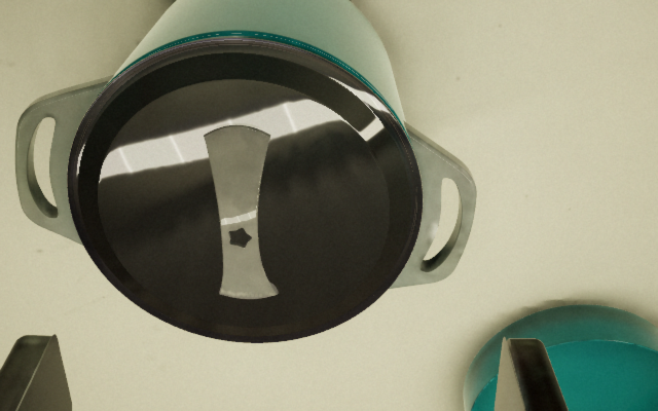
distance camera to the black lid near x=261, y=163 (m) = 0.228
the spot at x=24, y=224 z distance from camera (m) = 0.358
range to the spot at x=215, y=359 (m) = 0.400
